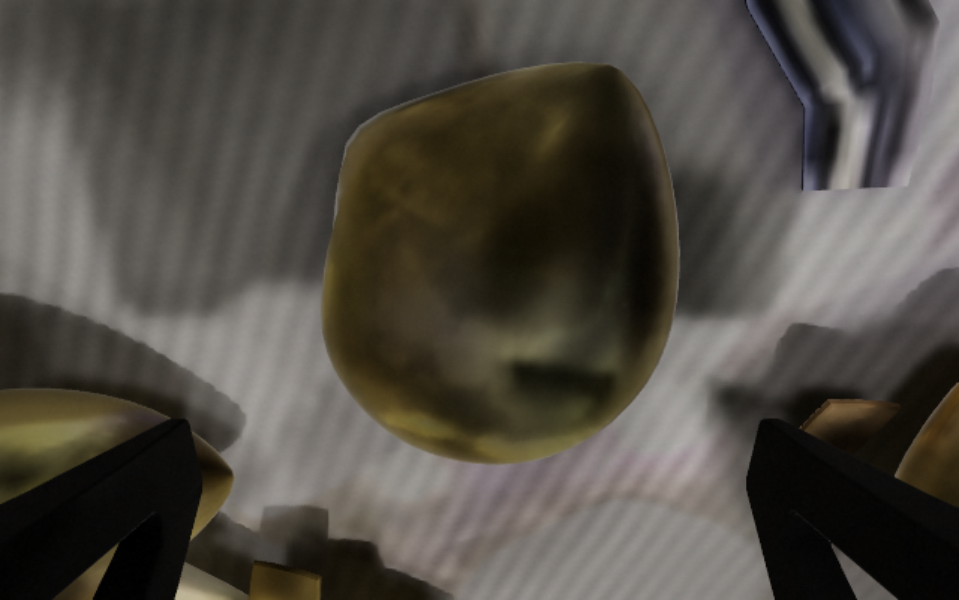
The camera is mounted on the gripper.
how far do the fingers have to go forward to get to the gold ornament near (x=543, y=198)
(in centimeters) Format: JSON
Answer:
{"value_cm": 2.4}
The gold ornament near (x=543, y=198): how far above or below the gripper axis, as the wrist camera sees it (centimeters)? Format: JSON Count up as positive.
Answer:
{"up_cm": 3.3}
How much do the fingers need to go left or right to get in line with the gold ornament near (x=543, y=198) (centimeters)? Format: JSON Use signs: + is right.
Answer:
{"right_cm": 1.2}
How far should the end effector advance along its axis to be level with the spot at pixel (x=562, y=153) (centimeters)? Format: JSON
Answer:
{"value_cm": 2.6}
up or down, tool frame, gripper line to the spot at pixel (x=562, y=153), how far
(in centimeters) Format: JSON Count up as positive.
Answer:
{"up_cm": 4.0}
